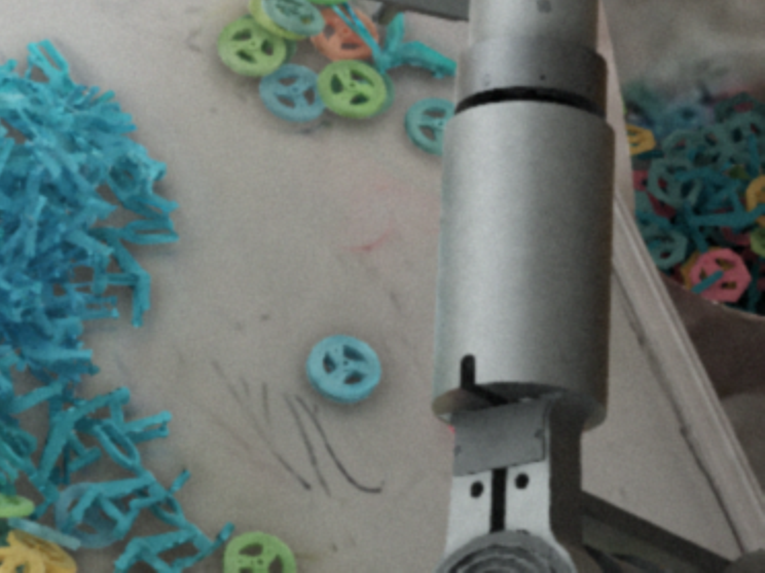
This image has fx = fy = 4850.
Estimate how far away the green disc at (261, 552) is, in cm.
203.8
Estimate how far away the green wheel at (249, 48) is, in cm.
217.2
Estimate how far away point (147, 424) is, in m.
1.975
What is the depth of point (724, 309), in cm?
226.5
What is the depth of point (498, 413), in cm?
163.6
